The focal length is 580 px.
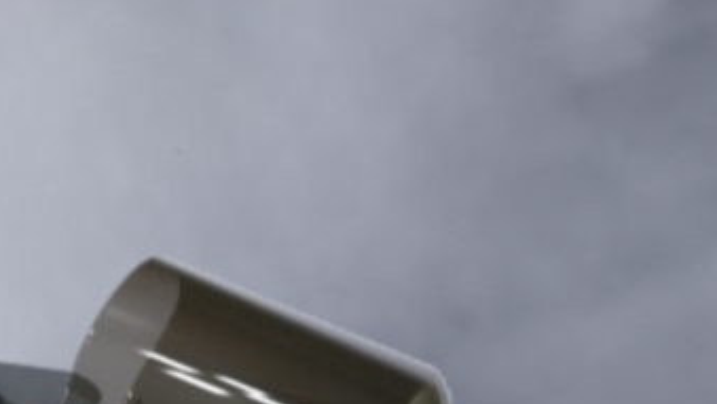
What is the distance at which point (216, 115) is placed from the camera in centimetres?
22.4

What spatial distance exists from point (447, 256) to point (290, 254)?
59 mm

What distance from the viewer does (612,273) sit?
211mm

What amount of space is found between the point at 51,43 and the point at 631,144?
0.218 m

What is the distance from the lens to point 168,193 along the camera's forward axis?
0.750 ft

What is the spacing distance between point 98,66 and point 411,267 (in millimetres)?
145

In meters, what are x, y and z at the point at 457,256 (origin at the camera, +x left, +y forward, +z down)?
(-0.035, 0.217, 0.021)

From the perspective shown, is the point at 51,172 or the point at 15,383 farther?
the point at 51,172

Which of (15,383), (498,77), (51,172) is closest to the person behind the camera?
(15,383)

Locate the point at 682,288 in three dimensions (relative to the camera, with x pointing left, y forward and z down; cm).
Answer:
(-10.8, 20.9, 3.1)

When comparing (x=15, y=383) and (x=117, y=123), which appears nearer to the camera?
(x=15, y=383)

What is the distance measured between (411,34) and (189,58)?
83mm

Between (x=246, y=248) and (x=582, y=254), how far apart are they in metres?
0.122

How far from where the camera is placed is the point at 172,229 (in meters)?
0.230

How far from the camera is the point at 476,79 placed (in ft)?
0.693

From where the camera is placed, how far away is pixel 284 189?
8.77 inches

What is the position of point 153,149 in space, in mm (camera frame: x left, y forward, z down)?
(82, 228, -20)

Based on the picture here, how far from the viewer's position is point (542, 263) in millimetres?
213

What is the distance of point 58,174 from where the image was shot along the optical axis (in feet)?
0.768

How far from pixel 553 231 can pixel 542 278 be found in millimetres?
17

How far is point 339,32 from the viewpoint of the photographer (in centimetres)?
21.6

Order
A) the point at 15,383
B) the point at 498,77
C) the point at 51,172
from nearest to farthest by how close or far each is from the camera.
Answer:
1. the point at 15,383
2. the point at 498,77
3. the point at 51,172

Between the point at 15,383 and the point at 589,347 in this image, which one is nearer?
the point at 15,383
